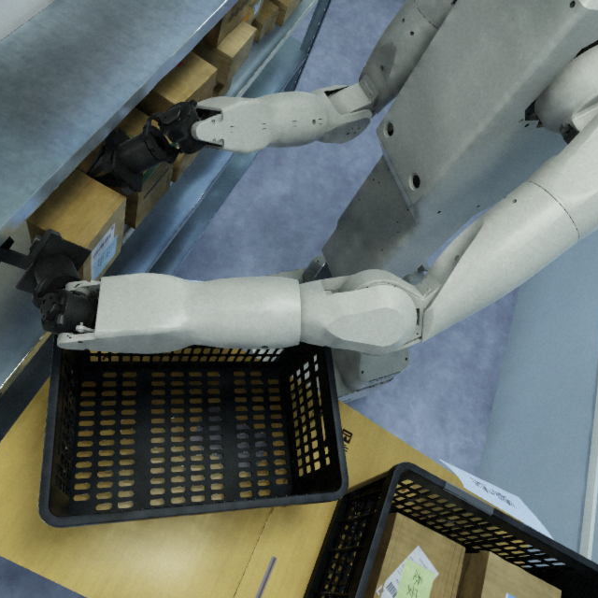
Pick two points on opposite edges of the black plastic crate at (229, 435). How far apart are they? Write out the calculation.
Physical size ~ 48.1 cm
Edges: (45, 430), (343, 439)
Size in the image = sqrt((343 - 45)**2 + (439 - 430)**2) = 298 px
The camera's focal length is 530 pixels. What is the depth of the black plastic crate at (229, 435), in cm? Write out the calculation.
Distance from the camera = focal length * physical size / size in the image = 530 * 48.1 / 298 = 85.5 cm
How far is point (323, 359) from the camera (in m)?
1.00
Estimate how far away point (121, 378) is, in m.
1.09
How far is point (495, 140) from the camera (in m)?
0.85
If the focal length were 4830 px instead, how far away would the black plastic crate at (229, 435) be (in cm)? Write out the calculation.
Distance from the camera = focal length * physical size / size in the image = 4830 * 48.1 / 298 = 779.6 cm
